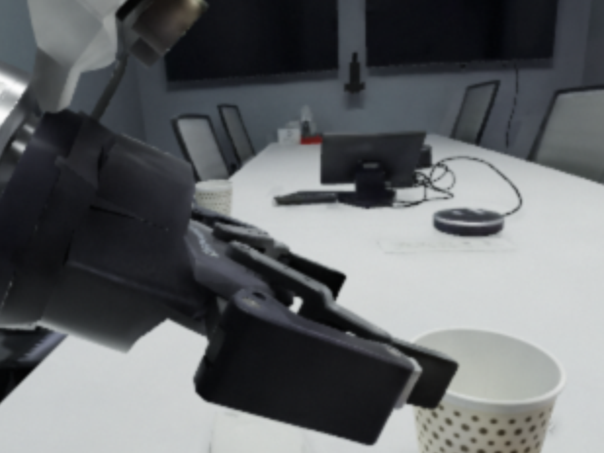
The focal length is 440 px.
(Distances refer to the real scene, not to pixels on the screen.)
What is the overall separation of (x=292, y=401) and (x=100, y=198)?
3.13 inches

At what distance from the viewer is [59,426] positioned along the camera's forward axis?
1.314 feet

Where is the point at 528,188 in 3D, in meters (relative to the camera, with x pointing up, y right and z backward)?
(0.111, 0.652, -1.305)

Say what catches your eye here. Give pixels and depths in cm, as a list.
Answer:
- black round microphone puck [442, 223]: 90.9 cm
- black touch panel [348, 163]: 118.4 cm

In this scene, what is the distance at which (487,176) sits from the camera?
4.969ft

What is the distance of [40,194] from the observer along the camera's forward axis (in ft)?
0.39

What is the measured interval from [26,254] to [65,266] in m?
0.01

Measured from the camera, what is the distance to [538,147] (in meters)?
1.81

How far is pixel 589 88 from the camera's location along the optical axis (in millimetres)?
1617

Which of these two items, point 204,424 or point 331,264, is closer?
point 204,424

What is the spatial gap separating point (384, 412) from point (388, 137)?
104.7cm

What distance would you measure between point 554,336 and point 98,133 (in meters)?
0.54

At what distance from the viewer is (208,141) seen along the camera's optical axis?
2.02 metres

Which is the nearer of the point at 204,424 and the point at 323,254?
the point at 204,424

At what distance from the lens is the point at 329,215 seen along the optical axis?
110.1cm

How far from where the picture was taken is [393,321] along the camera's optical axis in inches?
22.44

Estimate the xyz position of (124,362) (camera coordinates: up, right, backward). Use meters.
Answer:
(-0.154, -0.203, -0.500)

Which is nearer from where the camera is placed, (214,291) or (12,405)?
(214,291)
